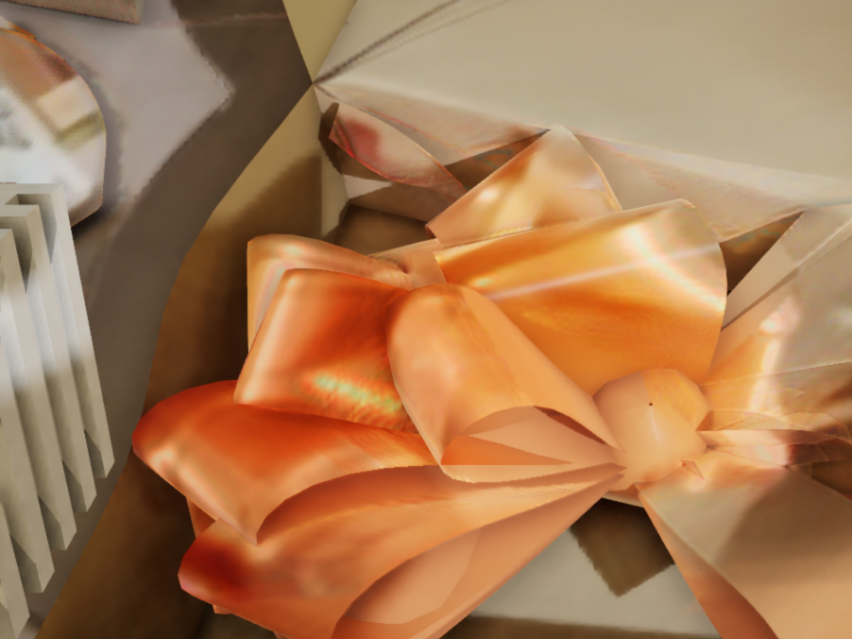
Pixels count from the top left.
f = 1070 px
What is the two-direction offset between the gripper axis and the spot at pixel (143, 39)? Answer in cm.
7.4 left, then 1.4 down

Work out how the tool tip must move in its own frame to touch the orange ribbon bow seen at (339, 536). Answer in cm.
2.1 left, then 5.4 down, then 5.0 forward

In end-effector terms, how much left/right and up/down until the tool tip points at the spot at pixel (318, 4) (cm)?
2.9 left, then 0.1 up

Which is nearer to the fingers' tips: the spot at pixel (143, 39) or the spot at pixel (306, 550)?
spot at pixel (306, 550)

